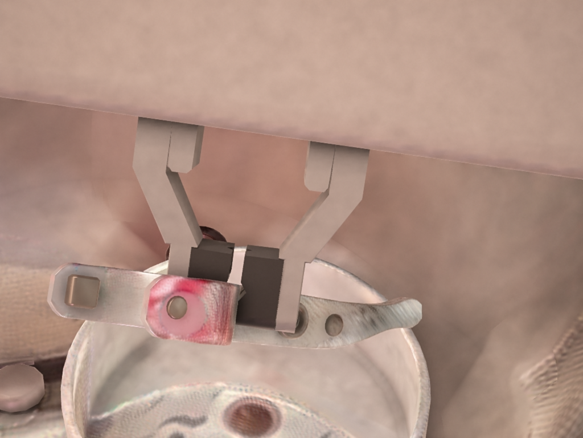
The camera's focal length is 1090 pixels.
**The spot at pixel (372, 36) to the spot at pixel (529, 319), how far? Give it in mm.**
~181 mm

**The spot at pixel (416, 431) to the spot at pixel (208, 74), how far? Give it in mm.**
~153 mm

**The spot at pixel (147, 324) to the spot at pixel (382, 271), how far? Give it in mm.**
~200 mm

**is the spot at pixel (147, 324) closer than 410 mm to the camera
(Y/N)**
Y

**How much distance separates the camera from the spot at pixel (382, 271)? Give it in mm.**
~425 mm

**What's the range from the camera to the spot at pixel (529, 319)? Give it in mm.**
~391 mm

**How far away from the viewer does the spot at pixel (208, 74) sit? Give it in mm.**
~242 mm

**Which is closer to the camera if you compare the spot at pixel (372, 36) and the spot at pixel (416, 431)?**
the spot at pixel (372, 36)

